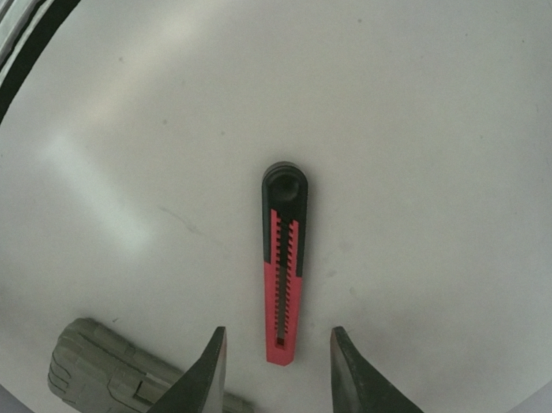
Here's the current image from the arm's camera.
Q: Estimate the depth separation of the grey tool container at (102, 384) relative to the spot at pixel (551, 113). (in cm)
A: 3.5 centimetres farther.
Q: Could you estimate how far the spot at pixel (64, 20) is from the camera? (in cm)
A: Its depth is about 13.0 centimetres.
Q: Which would the camera see as farther away: the red utility knife at (286, 187) or the spot at pixel (8, 379)?
A: The spot at pixel (8, 379) is farther.
Q: Depth estimate for the spot at pixel (546, 376), please. (in cm)
A: Around 27.0 centimetres.
Q: Depth of the spot at pixel (83, 42) from the viewer? (in cm)
A: It's roughly 13.7 centimetres from the lens.
Q: So how far away from us is the spot at pixel (219, 299) in this picture? (in cm)
A: About 20.2 centimetres from the camera.
